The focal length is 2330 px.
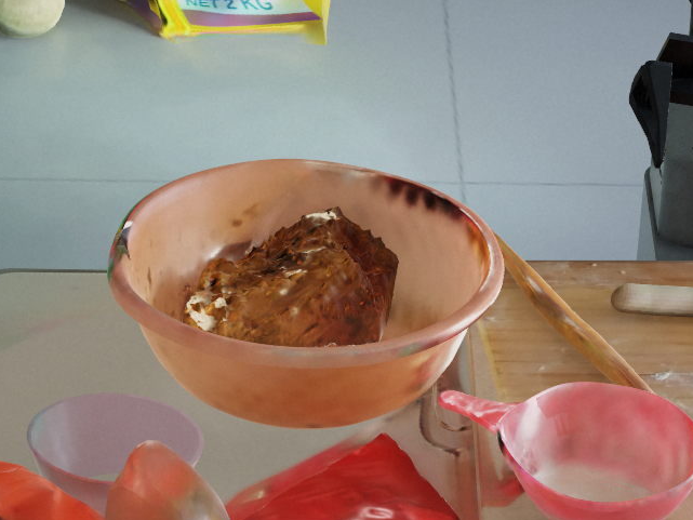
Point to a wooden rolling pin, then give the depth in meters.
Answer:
[586, 342], 2.091 meters

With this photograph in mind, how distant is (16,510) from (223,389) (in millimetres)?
296

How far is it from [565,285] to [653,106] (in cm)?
42.1

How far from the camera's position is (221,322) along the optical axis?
2.08m

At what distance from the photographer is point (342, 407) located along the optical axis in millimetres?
1977

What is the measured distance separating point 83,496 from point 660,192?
1.04 m

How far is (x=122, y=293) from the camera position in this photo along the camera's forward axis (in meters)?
1.99

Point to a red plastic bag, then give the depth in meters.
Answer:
[10,502], 1.737 meters

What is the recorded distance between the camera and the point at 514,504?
1912 millimetres

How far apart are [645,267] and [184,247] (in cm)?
44.7

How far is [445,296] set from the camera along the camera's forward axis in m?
2.15

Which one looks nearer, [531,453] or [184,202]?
[531,453]

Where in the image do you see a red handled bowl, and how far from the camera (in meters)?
[645,464], 1.949 meters

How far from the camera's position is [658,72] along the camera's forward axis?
5.965 ft

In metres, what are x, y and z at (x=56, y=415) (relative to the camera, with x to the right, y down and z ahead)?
(-0.243, 0.131, 1.949)

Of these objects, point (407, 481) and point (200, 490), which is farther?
point (407, 481)

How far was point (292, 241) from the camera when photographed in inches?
85.38

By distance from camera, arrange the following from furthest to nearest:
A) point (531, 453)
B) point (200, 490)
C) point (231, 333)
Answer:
point (231, 333), point (531, 453), point (200, 490)

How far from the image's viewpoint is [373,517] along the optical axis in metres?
1.88

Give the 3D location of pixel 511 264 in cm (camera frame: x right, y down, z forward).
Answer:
(15.7, 0.4, 221.8)
